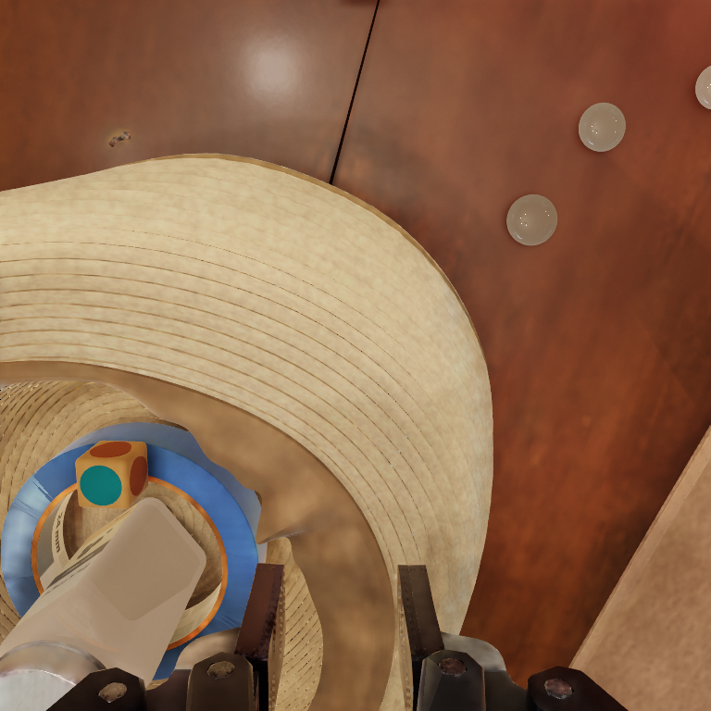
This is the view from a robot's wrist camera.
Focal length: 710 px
Operator: How much distance separates the camera from the wooden die at pixel (112, 481)?
Robot: 0.261 m
Operator: Depth estimate for the point at (487, 424), please.
Robot: 0.252 m
Operator: distance from camera to the point at (57, 679)?
Robot: 0.215 m
Operator: Which sits in front relative to the camera, the point at (297, 494) or the glass pebble at pixel (592, 132)?
Robot: The point at (297, 494)
Operator: From the viewpoint of this shot, is the point at (290, 323) under 0.4 m away?
Robot: Yes
Operator: Please tell me the depth of the point at (56, 295) as seen from the camera.
Robot: 0.203 m
